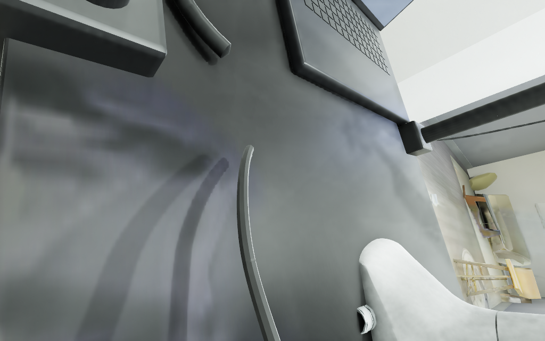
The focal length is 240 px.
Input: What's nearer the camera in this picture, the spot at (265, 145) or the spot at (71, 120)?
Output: spot at (71, 120)
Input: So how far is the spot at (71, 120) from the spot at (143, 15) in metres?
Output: 0.07
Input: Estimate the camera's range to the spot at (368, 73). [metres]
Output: 0.40
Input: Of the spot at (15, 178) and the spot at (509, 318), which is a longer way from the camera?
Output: spot at (509, 318)
